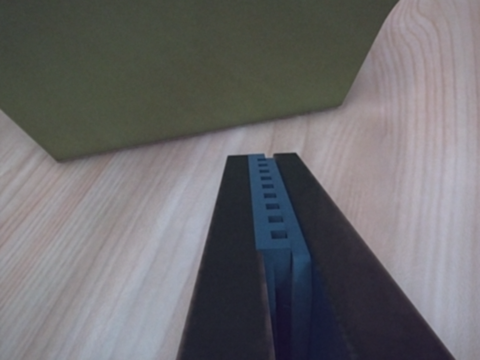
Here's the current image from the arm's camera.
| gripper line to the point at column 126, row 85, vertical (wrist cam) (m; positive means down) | -0.026 |
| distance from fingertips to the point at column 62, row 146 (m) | 0.099 |
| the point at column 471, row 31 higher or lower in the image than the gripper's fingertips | higher |
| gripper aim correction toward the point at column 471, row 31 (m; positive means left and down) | (-0.124, -0.050) |
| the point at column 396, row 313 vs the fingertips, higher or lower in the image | lower |
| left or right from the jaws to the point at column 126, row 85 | left |
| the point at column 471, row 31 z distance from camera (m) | 0.164 |
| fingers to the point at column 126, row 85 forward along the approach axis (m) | 0.043 |
